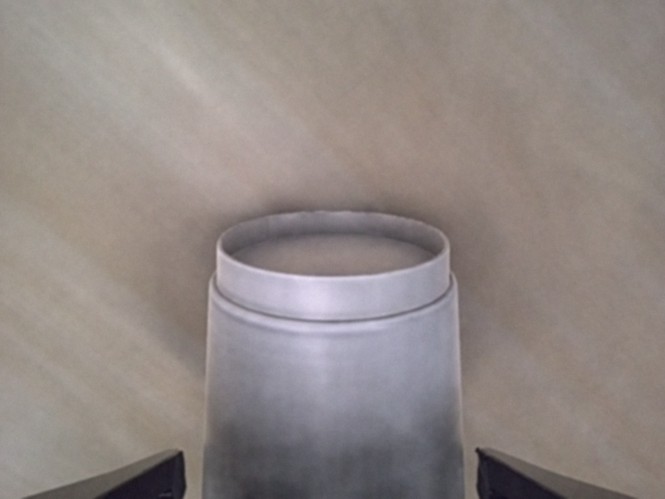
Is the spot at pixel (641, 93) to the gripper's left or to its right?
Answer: right
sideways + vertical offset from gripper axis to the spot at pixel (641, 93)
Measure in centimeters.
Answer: 8.9 cm right, 11.2 cm up
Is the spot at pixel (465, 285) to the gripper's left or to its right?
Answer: right
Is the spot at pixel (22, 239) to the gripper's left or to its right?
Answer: left
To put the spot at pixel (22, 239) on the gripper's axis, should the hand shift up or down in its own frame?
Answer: up
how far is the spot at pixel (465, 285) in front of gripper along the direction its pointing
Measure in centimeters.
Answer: 2.2 cm
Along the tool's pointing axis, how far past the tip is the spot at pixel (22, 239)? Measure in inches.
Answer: 0.6 in
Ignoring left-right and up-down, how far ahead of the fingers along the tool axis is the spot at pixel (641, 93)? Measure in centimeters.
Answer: 0.5 cm
